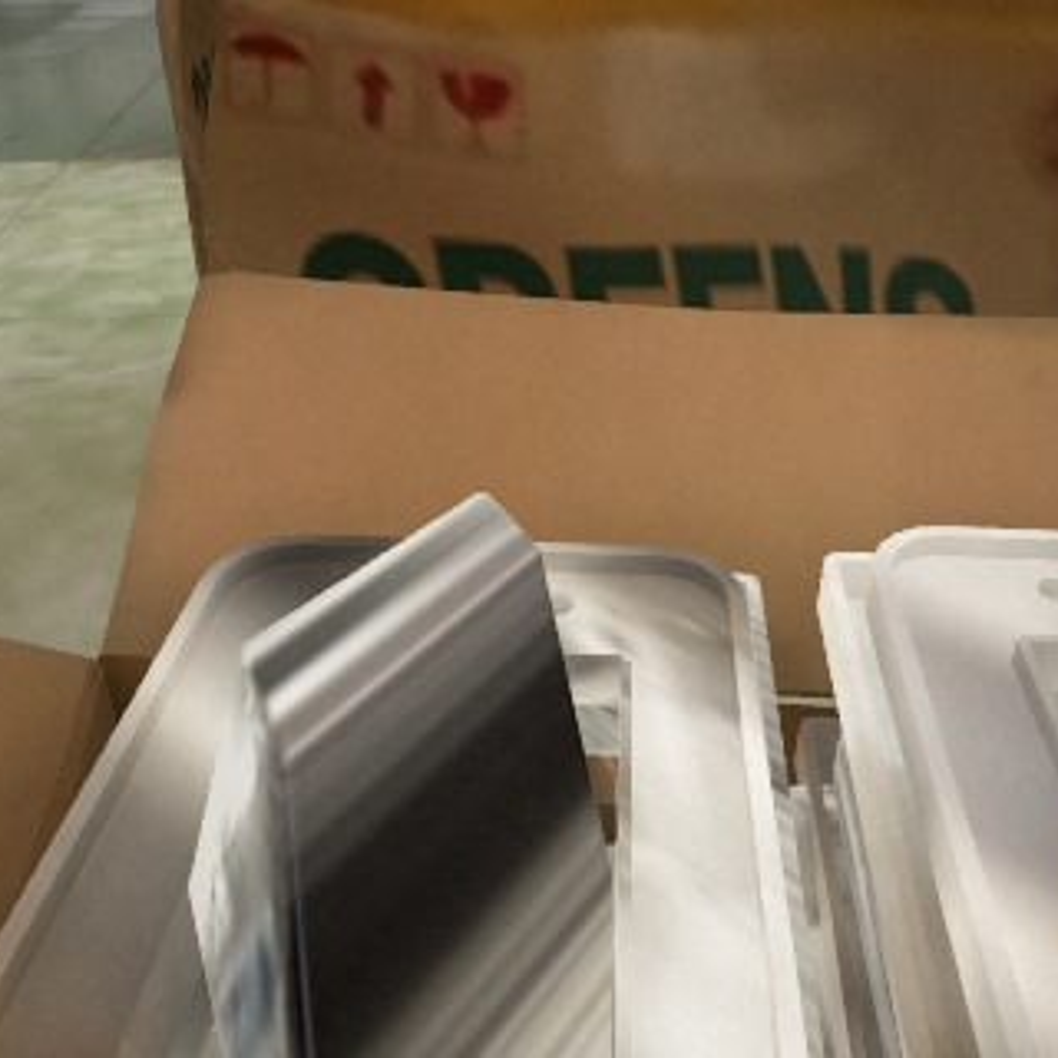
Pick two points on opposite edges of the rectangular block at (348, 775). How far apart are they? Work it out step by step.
Actual size ≈ 2.9 cm
Edges: (214, 775), (588, 775)
Size in pixels = 588 - 214 = 374 px
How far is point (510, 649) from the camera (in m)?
0.088
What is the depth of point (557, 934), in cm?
7.7
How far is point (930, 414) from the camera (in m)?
0.183
